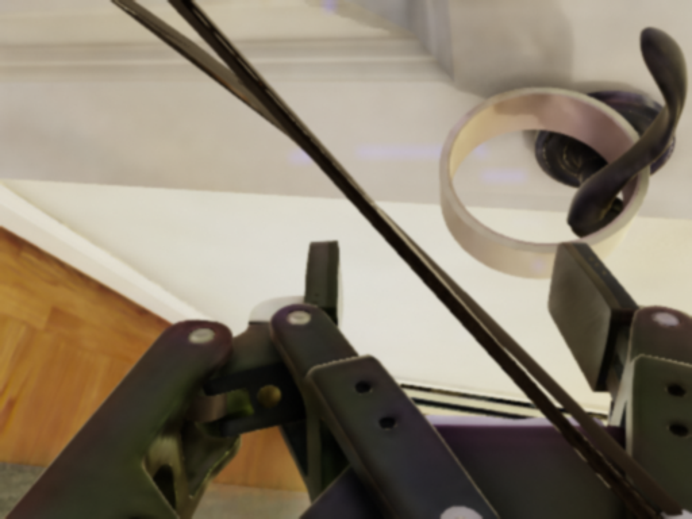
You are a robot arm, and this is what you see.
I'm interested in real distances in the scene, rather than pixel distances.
> What distance separates the spot at (454, 376) from the spot at (533, 441)? Roughly is fine.
155 centimeters.
> Would you say the spot at (62, 462) sits under 21 centimeters away from the camera? (yes/no)
Yes.
> what is distance between the spot at (34, 153) and the spot at (70, 166)
Roughly is fine.
3 centimeters.
